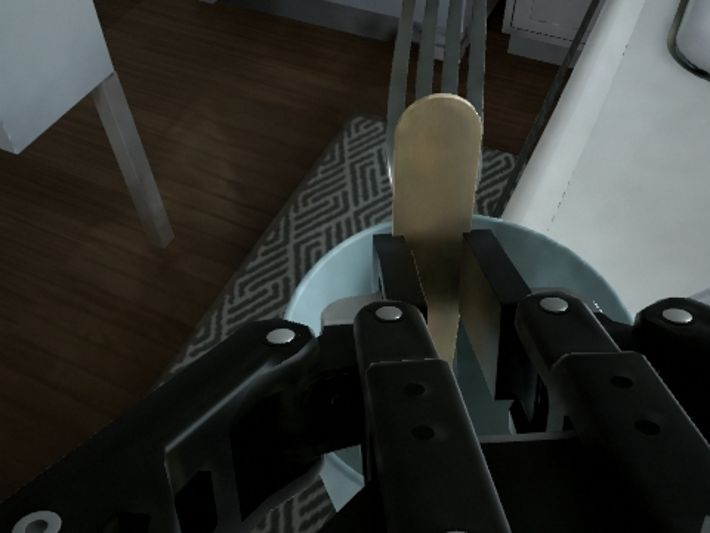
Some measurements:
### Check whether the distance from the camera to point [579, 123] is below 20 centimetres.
No.

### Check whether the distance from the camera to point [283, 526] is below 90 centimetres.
No.

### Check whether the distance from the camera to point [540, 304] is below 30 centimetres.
Yes.

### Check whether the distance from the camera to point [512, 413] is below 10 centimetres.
No.

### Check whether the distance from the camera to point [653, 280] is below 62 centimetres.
Yes.

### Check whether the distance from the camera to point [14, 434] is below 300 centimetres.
Yes.

